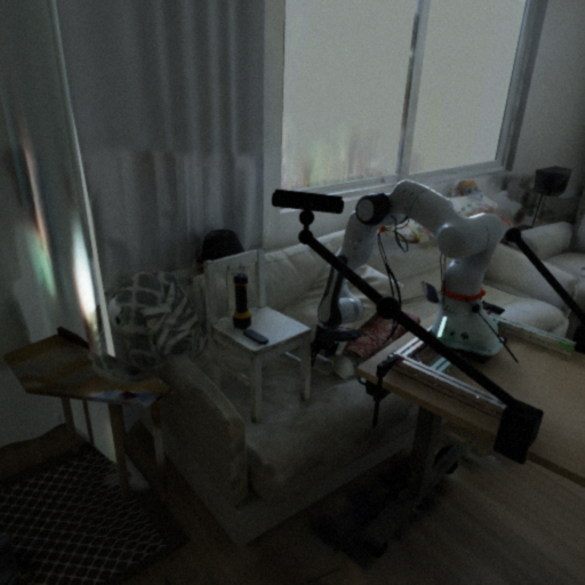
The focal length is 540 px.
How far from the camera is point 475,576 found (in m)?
1.856

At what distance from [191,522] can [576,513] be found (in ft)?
4.886

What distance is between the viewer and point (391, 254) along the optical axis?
9.194 feet

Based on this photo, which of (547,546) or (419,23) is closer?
(547,546)

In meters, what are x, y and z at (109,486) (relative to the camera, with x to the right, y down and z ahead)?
(-0.732, 0.773, 2.156)

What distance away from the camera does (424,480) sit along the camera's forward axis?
78.75 inches

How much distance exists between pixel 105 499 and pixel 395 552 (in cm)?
111.3

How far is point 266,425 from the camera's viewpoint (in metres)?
1.908

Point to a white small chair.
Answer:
(263, 322)

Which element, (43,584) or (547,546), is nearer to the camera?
(43,584)

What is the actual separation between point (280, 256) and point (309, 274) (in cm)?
15.2

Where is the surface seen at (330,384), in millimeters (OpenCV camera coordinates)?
(155, 371, 2182)

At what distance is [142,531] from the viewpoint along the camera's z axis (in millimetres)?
1970

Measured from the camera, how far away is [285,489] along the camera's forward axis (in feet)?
5.835

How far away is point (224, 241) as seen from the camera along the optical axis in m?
2.299

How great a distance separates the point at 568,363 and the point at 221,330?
116.1cm

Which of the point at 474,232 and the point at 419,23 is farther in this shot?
the point at 419,23

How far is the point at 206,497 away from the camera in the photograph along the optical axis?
1988 millimetres
